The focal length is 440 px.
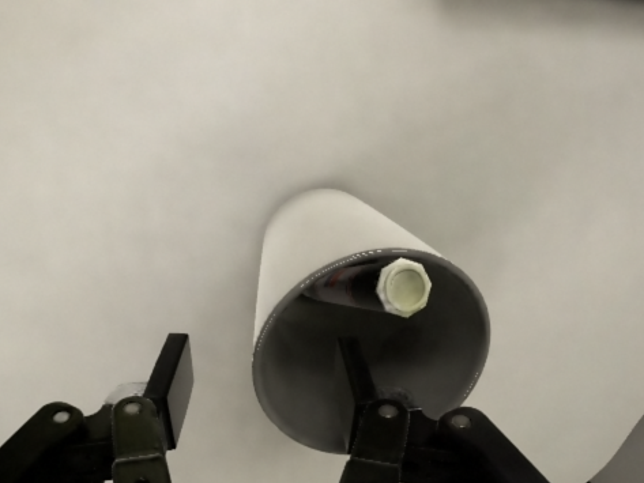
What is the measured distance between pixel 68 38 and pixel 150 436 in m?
0.22

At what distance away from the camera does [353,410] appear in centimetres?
11.6

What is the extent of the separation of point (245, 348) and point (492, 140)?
0.21 metres

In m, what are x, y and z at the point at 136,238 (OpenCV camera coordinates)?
(-0.109, -0.001, 0.244)

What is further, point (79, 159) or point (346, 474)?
point (79, 159)

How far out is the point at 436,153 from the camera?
0.26m

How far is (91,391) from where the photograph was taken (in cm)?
27.2

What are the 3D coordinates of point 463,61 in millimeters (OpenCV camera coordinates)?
(87, -106, 241)

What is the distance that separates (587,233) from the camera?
0.29m

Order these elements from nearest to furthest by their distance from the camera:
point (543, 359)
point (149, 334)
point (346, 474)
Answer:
point (346, 474)
point (149, 334)
point (543, 359)

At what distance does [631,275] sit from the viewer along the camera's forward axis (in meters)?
0.32

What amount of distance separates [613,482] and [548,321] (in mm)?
567

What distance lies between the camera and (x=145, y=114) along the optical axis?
0.22 m

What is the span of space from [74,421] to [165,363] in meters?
0.04

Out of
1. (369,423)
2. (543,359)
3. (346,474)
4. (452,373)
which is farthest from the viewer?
(543,359)

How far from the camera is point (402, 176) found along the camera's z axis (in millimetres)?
257

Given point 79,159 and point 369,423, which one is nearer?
point 369,423

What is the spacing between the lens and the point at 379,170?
0.833ft

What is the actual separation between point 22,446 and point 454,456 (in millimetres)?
105

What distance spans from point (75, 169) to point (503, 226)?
0.889 ft

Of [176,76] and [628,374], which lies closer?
[176,76]

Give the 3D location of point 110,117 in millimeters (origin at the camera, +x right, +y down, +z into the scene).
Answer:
(-117, -70, 220)

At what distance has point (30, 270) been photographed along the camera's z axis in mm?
238
